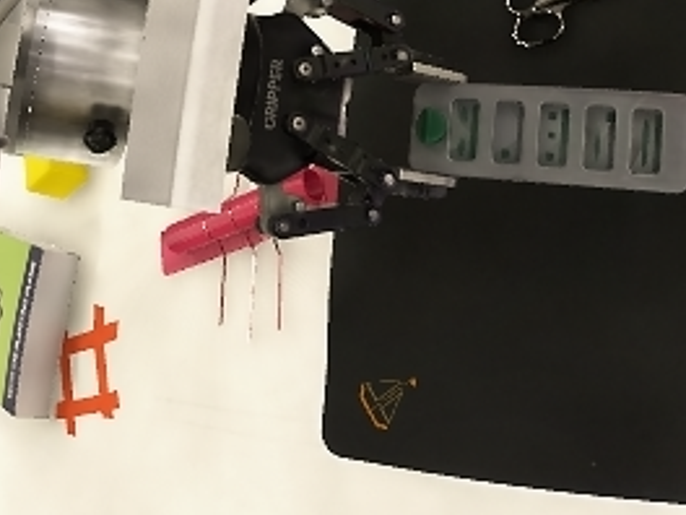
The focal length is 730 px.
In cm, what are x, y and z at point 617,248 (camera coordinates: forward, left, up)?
(41.0, -16.2, 0.4)

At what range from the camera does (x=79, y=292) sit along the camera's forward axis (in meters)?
0.715

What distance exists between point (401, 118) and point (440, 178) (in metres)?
0.147

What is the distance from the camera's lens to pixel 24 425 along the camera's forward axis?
2.461 ft

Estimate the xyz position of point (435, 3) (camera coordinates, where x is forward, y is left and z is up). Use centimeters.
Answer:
(51.0, -6.7, 18.6)

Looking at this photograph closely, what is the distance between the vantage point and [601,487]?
1.302 ft

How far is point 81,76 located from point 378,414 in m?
0.311

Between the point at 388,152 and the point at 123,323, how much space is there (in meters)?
0.316

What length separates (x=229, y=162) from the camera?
0.835 feet

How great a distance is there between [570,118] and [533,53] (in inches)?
4.98

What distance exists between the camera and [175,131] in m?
0.229

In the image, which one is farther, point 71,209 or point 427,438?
point 71,209

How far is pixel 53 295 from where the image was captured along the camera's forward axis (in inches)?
27.70

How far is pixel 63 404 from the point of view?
70.8cm

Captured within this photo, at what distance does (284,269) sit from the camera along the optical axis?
0.560m

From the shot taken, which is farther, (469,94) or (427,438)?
(427,438)

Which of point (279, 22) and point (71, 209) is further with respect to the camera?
point (71, 209)
